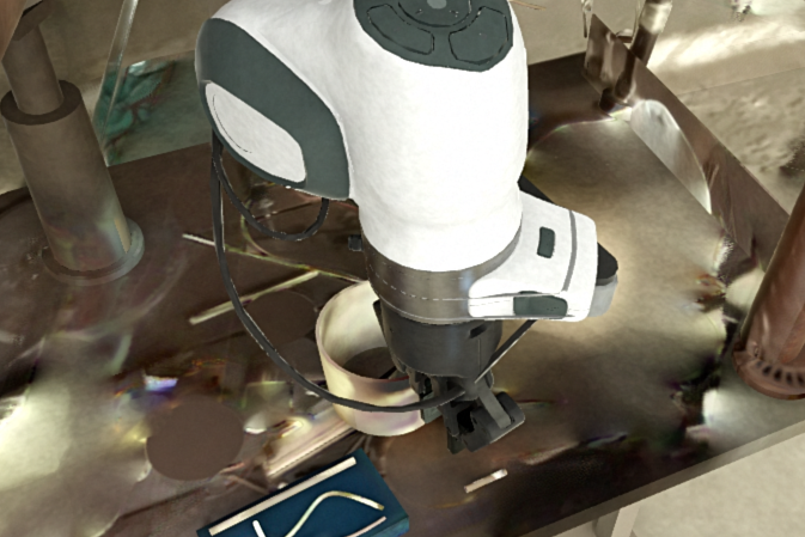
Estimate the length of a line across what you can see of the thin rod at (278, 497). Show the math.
Physical size ~ 11.7 cm
Edge pixels: (210, 532), (353, 460)
Size in pixels = sqrt((353 - 210)**2 + (532 - 460)**2) = 160 px
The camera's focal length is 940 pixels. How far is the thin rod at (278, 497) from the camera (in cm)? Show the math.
Distance from the camera = focal length * physical size / size in pixels = 940 * 11.7 / 160 = 68.7 cm
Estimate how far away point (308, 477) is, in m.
0.720
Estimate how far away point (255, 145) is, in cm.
47.2
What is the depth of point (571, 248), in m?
0.523
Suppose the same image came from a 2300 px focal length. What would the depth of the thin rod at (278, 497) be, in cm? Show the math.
Distance from the camera = focal length * physical size / size in pixels = 2300 * 11.7 / 160 = 168.2 cm
